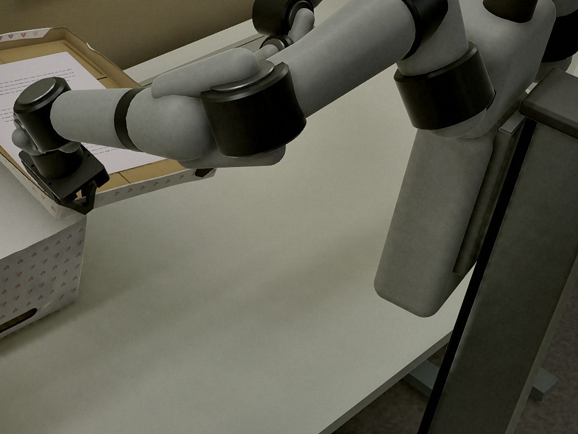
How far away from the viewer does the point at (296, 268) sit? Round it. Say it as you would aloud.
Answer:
Six feet.
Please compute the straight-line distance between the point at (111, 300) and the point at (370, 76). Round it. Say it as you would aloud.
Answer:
Two feet.
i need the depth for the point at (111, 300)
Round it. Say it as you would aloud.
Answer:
Six feet.
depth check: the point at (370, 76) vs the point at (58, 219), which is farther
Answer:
The point at (58, 219).
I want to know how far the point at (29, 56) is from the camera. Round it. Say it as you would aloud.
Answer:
Six feet.
